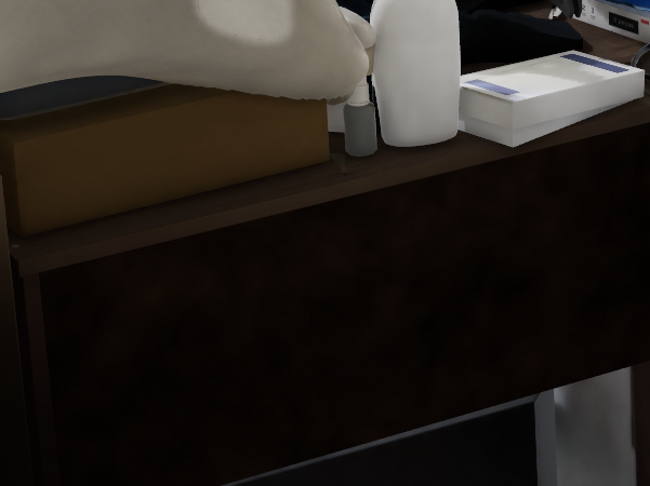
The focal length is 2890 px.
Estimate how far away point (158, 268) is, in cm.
257.5
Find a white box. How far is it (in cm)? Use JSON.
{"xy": [477, 126], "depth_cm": 265.4}
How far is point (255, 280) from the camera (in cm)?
262.9
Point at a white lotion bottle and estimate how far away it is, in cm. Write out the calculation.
Pixel: (414, 77)
Endpoints: (375, 43), (459, 38)
Apparent size = sqrt((459 - 375)**2 + (43 - 38)**2) = 84 px
Actual size ~ 7.8 cm
Depth = focal length * actual size / apparent size = 2890 * 7.8 / 84 = 268.4 cm
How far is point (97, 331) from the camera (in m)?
2.561
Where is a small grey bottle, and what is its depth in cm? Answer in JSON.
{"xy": [356, 144], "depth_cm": 261.5}
